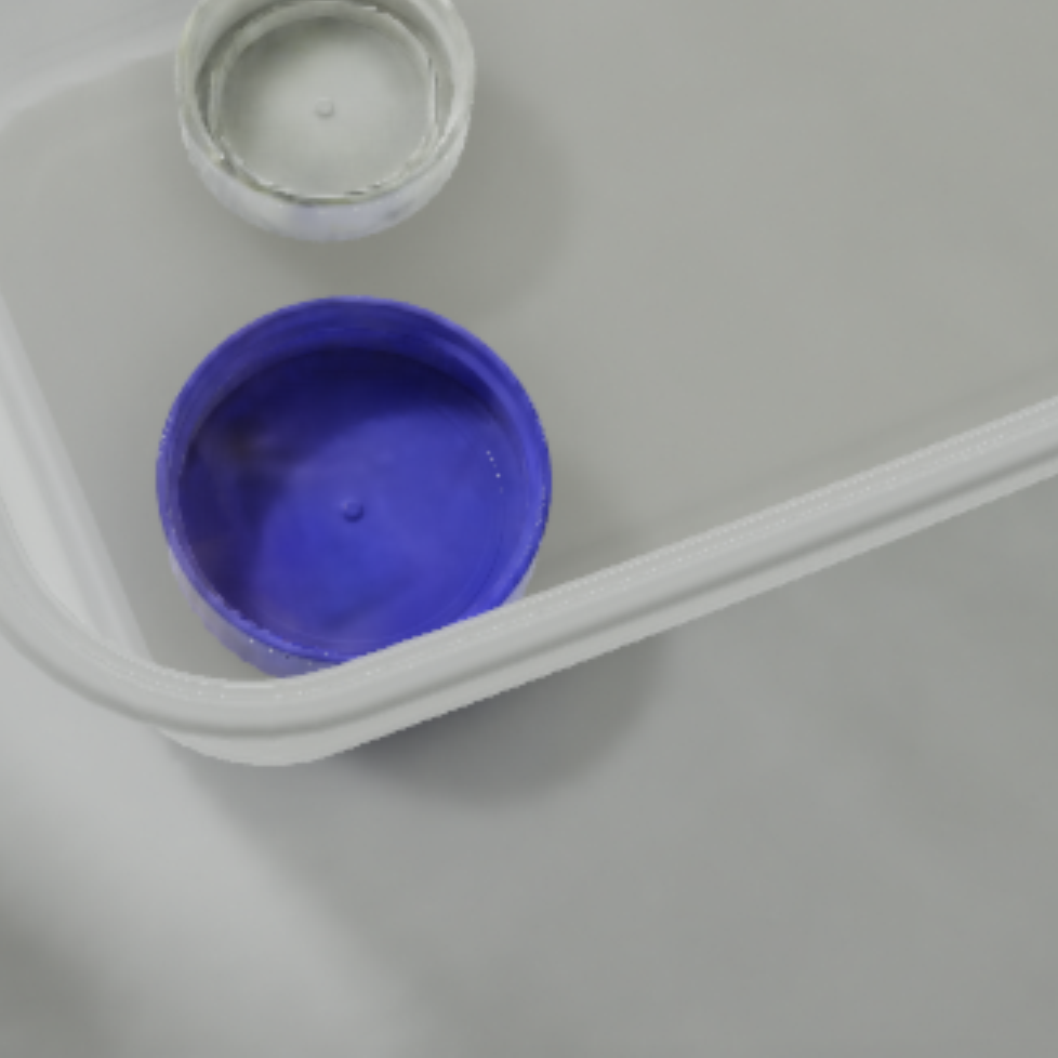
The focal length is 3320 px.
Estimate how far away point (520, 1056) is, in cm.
32.5
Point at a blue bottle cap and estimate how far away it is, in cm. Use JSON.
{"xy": [300, 501], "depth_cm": 34.5}
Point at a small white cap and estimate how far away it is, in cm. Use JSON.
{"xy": [306, 63], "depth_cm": 36.7}
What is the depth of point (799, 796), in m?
0.335
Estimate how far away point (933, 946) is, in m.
0.328
